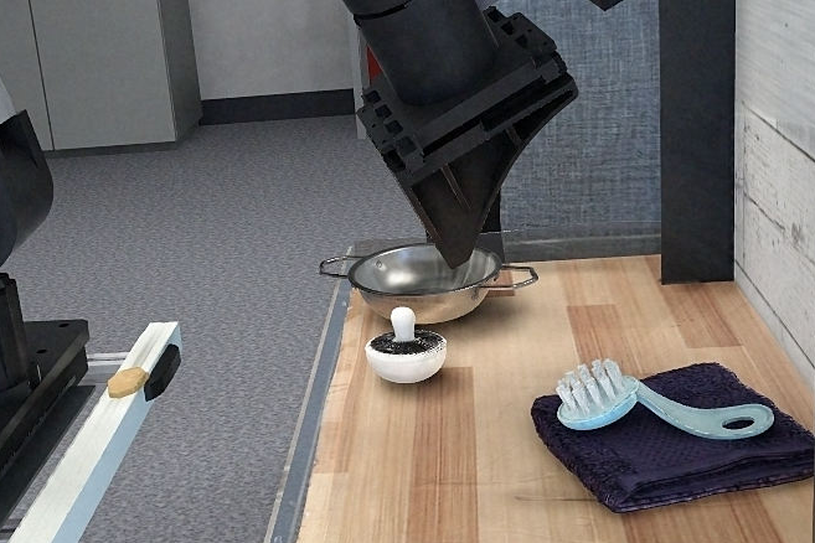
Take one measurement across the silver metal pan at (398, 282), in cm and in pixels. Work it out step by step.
Real span ≈ 11.2 cm
Edge pixels: (356, 289), (535, 273)
Span in the image = sqrt((535 - 356)^2 + (289 - 273)^2) = 180 px
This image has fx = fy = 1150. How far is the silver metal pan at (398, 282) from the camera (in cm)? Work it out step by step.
Depth = focal length * real span / span in the image = 1150 * 11.2 / 180 = 71.6 cm
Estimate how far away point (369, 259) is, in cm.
76.8
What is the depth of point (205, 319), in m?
2.466
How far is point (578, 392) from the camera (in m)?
0.540
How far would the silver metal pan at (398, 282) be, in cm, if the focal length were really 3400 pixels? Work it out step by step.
Depth = focal length * real span / span in the image = 3400 * 11.2 / 180 = 211.6 cm
